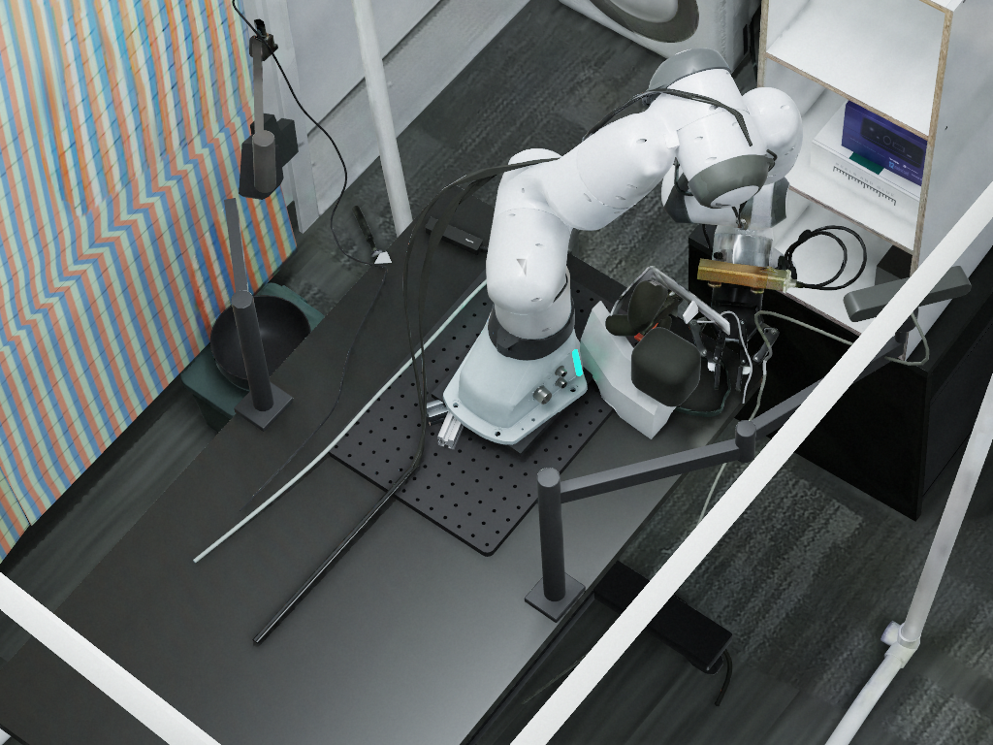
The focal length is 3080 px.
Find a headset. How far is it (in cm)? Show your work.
Pixel: (663, 374)
Edge pixels: (595, 306), (696, 386)
Size in pixels = √((696 − 595)² + (386 − 306)²) = 129 px
Physical size ≈ 19.3 cm
Depth = focal length × physical size / size in pixels = 3080 × 19.3 / 129 = 460.8 cm
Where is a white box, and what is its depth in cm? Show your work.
Pixel: (866, 186)
Edge pixels: (823, 127), (900, 219)
Size in pixels = √((900 − 823)² + (219 − 127)²) = 120 px
Physical size ≈ 19.0 cm
Depth = focal length × physical size / size in pixels = 3080 × 19.0 / 120 = 487.7 cm
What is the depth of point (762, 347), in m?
4.55
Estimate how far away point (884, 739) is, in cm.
525.0
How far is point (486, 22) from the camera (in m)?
6.11
